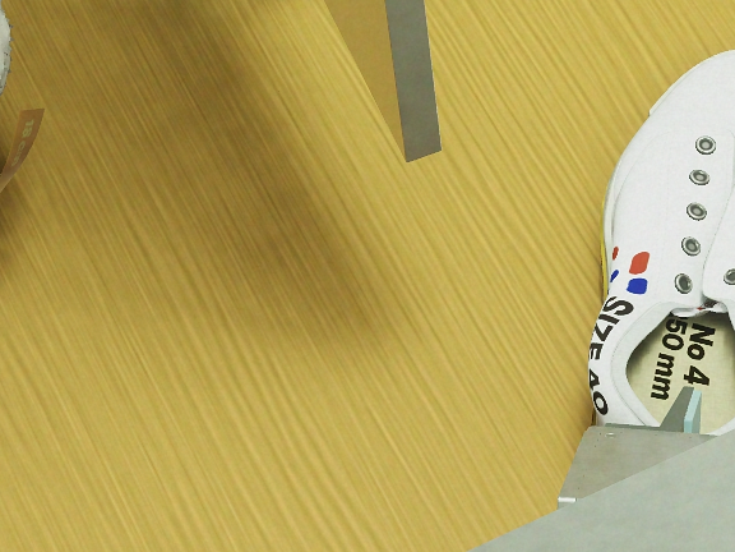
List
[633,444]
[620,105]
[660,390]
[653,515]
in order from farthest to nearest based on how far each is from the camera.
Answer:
[620,105]
[660,390]
[633,444]
[653,515]

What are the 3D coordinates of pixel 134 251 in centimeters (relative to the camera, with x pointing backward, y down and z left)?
(-157.3, -1.1, 10.1)

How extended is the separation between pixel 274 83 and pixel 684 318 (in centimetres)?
23.7

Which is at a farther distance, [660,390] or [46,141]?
[46,141]

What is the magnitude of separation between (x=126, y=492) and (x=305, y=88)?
0.224 meters

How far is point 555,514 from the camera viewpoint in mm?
554

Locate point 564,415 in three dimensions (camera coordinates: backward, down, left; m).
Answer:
(-1.499, 0.058, -0.082)

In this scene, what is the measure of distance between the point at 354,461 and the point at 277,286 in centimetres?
9.9

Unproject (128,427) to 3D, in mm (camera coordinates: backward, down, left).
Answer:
(-1517, 63, 100)

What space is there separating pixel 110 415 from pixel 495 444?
0.537ft

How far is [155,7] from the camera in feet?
5.439

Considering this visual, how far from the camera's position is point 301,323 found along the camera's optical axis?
154.1 cm

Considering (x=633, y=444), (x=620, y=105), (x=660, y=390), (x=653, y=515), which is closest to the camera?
(x=653, y=515)

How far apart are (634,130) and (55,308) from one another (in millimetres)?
265

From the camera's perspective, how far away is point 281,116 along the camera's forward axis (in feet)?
5.285

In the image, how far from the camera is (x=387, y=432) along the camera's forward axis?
150.2 centimetres

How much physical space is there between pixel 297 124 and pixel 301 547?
223 millimetres

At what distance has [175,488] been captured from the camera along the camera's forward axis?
149.6cm

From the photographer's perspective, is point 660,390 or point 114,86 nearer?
point 660,390

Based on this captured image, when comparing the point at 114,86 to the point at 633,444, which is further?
the point at 114,86

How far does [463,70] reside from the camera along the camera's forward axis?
1617 mm

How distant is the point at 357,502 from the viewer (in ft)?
4.865

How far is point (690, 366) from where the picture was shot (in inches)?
58.44
